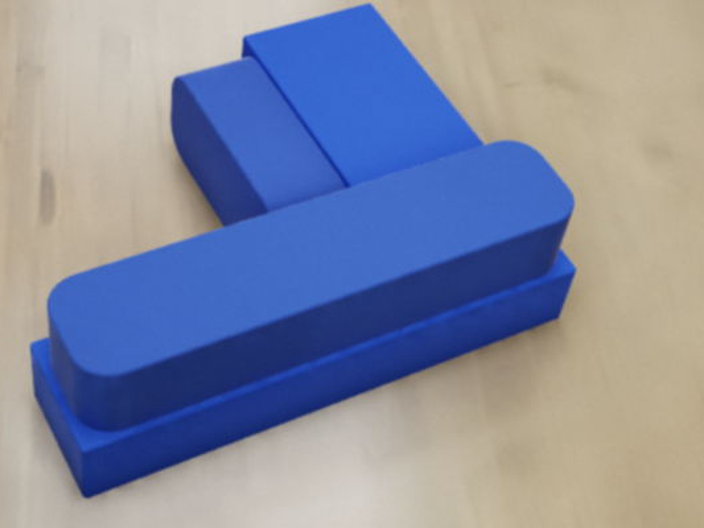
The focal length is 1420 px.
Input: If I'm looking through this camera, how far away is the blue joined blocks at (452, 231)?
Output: 320 millimetres
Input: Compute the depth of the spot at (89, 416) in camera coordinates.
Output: 296 millimetres
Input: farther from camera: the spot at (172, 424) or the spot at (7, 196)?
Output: the spot at (7, 196)
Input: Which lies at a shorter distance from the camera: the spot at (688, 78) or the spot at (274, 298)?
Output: the spot at (274, 298)
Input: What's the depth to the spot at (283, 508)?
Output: 315 millimetres
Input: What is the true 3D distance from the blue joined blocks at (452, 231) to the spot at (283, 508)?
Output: 72 millimetres
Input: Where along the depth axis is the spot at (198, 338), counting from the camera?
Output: 293 millimetres
